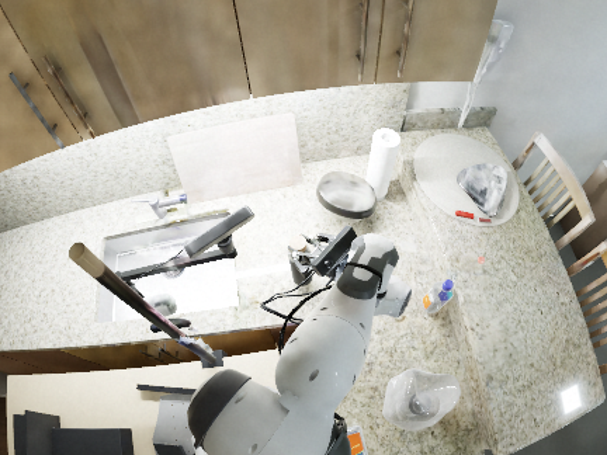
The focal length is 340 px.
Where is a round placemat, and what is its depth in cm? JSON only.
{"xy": [441, 191], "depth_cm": 109.6}
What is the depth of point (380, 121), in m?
1.195
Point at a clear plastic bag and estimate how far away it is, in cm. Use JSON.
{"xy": [427, 400], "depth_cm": 77.7}
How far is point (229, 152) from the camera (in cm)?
120.6
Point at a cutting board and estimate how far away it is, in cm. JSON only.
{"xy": [246, 165], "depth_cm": 124.6}
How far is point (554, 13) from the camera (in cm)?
70.6
